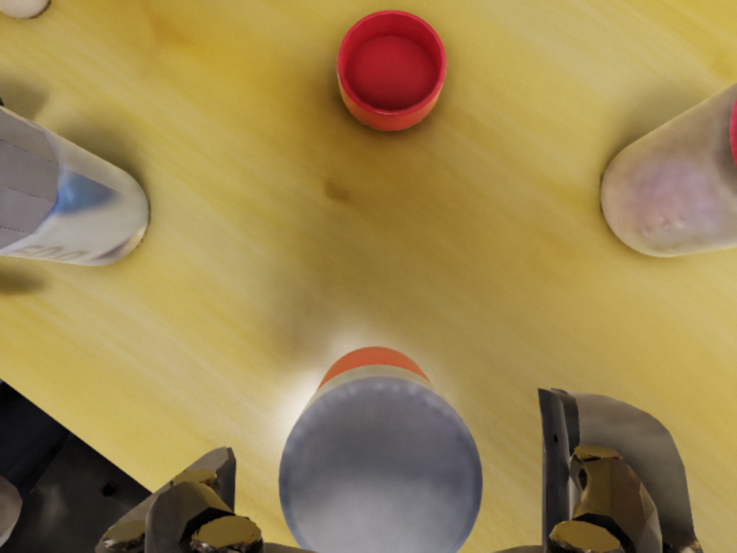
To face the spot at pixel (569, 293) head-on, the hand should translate 9.9 cm to the right and 5.6 cm up.
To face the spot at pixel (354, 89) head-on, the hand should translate 1.2 cm to the left and 16.2 cm up.
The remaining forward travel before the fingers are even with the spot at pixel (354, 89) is 8.3 cm.
